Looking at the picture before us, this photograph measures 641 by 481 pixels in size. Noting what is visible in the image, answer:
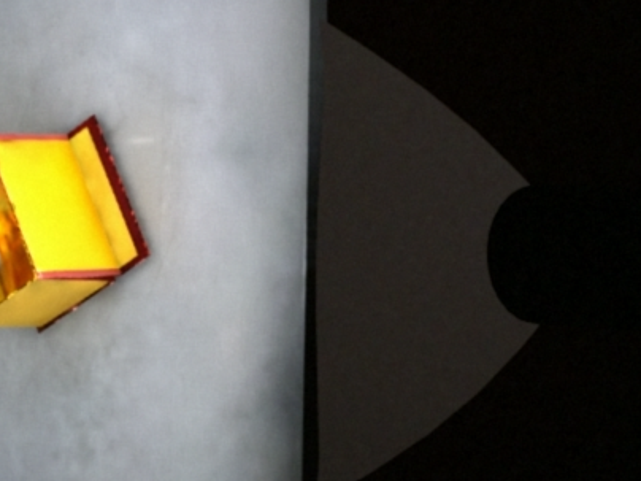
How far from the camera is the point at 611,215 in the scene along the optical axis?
247.8 cm

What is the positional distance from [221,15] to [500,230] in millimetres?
795

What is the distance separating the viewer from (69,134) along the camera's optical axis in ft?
10.99

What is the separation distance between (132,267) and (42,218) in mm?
90

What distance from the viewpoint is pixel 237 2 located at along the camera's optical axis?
3.24 m

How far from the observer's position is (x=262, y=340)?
321.8cm

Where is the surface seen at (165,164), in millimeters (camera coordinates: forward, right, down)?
(3288, -132, -65)

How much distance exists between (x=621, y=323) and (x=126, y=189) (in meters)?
0.90

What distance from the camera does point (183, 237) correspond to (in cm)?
327.4

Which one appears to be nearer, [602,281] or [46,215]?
[602,281]

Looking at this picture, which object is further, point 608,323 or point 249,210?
point 249,210

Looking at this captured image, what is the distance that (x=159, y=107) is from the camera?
10.808 ft

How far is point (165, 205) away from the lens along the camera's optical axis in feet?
10.79

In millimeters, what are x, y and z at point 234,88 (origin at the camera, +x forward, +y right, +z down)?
(3244, -73, -128)

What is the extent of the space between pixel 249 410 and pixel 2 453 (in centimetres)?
28.4

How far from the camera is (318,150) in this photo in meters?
3.20

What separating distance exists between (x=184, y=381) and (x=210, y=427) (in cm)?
4.8

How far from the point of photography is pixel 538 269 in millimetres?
2491

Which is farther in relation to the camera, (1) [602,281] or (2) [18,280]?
(2) [18,280]

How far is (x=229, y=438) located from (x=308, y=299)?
0.14 metres

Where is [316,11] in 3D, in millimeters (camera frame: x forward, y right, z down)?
(3203, -3, -190)
